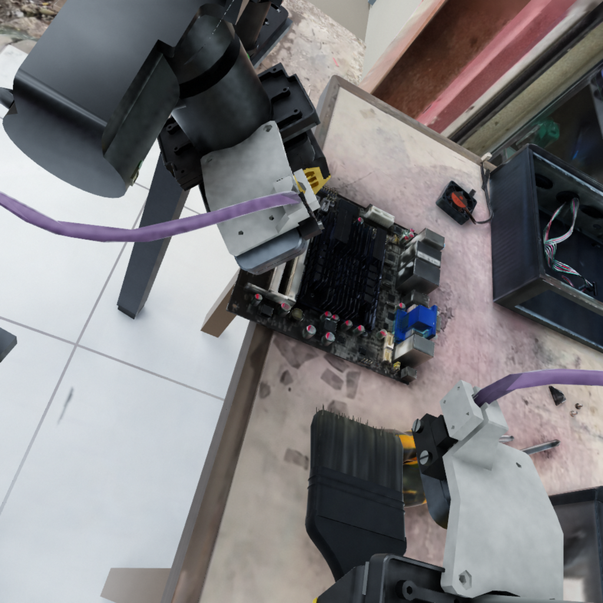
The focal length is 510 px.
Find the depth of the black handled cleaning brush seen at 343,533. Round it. About 0.28 m
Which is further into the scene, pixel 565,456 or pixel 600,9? Pixel 600,9
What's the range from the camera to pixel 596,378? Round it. About 0.19 m
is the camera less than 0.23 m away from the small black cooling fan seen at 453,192 No
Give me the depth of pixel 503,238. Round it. About 0.56 m
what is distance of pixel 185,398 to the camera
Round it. About 1.00 m
